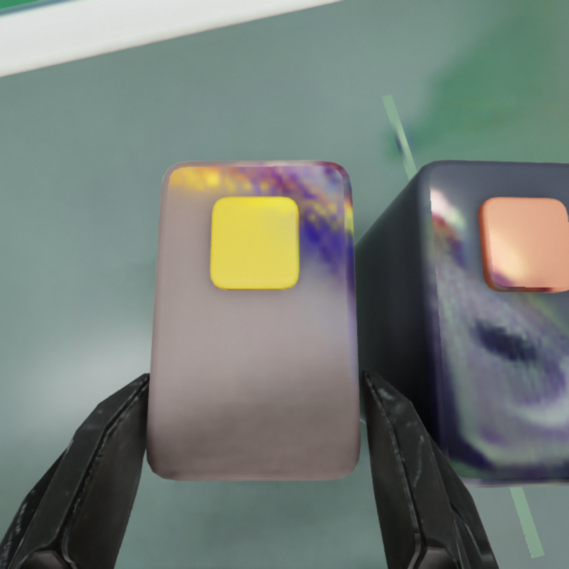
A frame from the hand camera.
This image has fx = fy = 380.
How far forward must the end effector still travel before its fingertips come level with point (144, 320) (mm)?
~67 mm
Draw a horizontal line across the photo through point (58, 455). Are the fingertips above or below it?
above
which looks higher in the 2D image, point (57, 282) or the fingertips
point (57, 282)
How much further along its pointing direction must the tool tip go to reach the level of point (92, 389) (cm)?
~4.3 cm
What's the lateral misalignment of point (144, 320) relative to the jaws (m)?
left by 0.064 m
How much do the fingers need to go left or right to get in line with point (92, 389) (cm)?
left by 8.7 cm
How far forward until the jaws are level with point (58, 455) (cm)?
~2.1 cm
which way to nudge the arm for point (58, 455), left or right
left
